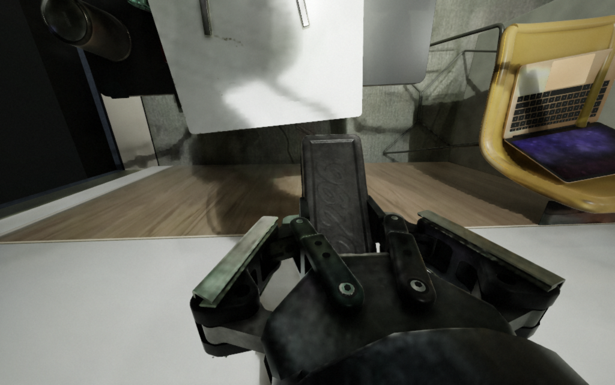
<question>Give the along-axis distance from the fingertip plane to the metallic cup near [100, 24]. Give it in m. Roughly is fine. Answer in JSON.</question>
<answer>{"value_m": 0.22}</answer>
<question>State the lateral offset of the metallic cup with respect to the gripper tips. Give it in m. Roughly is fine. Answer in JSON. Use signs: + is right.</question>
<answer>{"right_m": -0.31}</answer>
